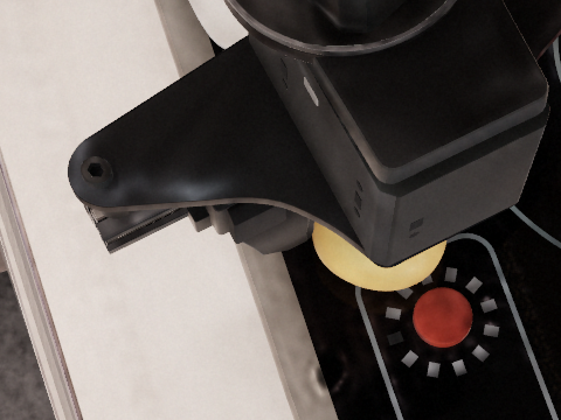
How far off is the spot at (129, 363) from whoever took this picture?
Roughly 37.5cm

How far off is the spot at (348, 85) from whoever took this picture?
Roughly 26.4cm

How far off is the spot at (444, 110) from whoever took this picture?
Roughly 26.3cm

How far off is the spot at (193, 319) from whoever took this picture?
Roughly 37.7cm

